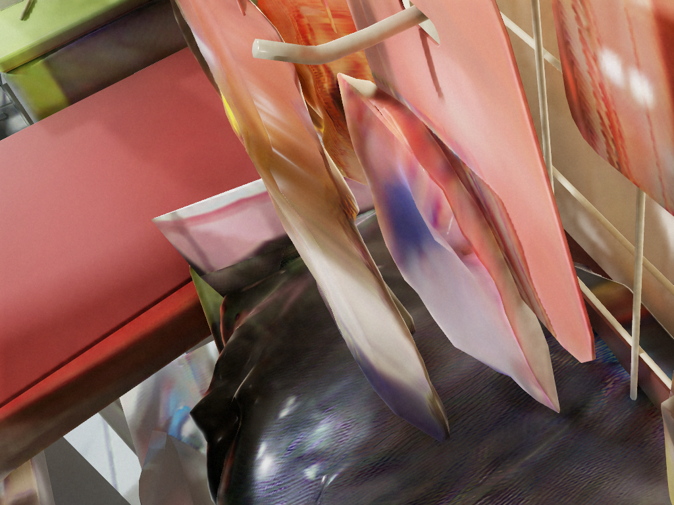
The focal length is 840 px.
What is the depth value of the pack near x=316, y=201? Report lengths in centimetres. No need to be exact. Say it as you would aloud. Twenty-three centimetres
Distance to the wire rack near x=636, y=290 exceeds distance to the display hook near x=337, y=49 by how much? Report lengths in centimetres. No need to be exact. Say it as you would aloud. Nine centimetres
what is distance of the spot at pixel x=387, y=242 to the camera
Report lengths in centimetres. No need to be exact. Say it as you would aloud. Twenty centimetres
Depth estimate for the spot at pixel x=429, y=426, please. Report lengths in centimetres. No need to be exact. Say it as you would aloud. Twenty-four centimetres
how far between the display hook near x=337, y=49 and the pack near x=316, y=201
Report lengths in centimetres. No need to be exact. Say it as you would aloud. Eight centimetres
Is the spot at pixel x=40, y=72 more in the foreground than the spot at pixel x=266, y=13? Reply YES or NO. NO
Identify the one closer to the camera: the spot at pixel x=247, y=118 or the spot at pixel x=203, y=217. The spot at pixel x=247, y=118
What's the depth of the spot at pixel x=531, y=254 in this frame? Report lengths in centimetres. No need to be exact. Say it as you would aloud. Sixteen centimetres
